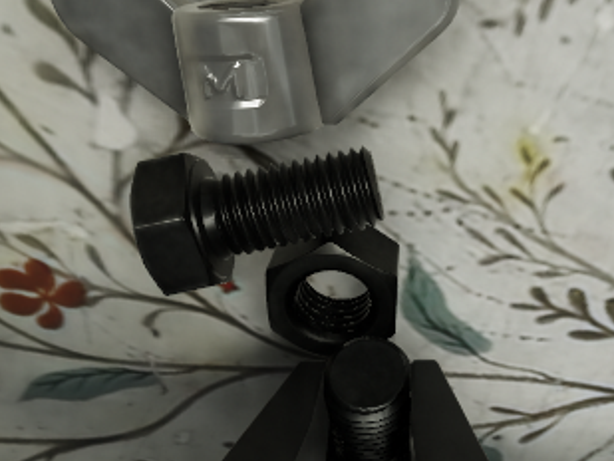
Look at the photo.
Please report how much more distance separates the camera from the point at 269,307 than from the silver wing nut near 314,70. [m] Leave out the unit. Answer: 0.023
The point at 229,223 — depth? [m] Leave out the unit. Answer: 0.091
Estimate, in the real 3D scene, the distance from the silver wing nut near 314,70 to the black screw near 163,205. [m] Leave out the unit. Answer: 0.028
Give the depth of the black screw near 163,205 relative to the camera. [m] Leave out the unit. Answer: 0.089
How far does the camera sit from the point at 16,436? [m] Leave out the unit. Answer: 0.148
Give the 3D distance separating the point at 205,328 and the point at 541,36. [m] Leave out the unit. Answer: 0.081
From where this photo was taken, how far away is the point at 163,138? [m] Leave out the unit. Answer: 0.105
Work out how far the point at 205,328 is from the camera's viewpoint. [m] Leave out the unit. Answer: 0.124
